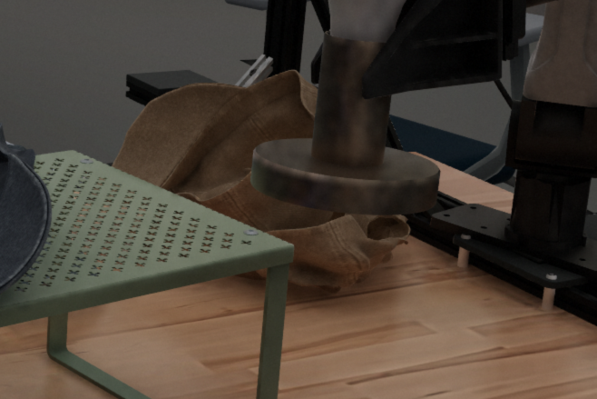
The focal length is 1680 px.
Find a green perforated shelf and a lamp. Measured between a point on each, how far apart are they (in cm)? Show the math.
Green perforated shelf: pixel (114, 285), depth ≈ 91.6 cm
Lamp: pixel (392, 184), depth ≈ 85.7 cm
Gap across the image ≈ 15.6 cm
Depth gap = 91.6 − 85.7 = 5.9 cm
Total distance = √(gap across the image² + depth gap²) = √(15.6² + 5.9²) = 16.7 cm
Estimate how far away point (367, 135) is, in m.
0.88
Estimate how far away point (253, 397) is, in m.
1.16
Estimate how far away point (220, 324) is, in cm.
128.4
